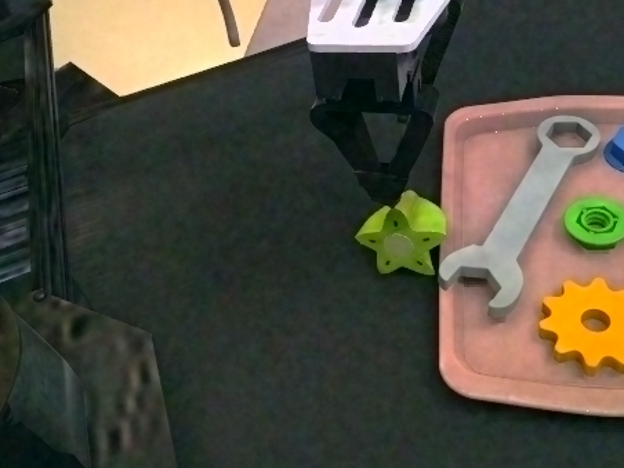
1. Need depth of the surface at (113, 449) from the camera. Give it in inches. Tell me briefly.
The surface at (113, 449) sits about 13.9 in away.
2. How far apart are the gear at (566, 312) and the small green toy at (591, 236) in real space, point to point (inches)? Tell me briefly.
They're about 2.0 in apart.
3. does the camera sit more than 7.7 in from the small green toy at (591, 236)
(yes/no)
Yes.
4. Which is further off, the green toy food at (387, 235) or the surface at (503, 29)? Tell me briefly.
Farther: the surface at (503, 29)
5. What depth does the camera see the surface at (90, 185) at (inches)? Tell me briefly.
Somewhere near 21.3 in.
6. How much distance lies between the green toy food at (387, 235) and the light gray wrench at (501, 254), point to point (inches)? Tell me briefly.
2.4 in or so.
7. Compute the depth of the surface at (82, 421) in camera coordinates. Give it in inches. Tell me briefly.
The surface at (82, 421) sits about 14.1 in away.
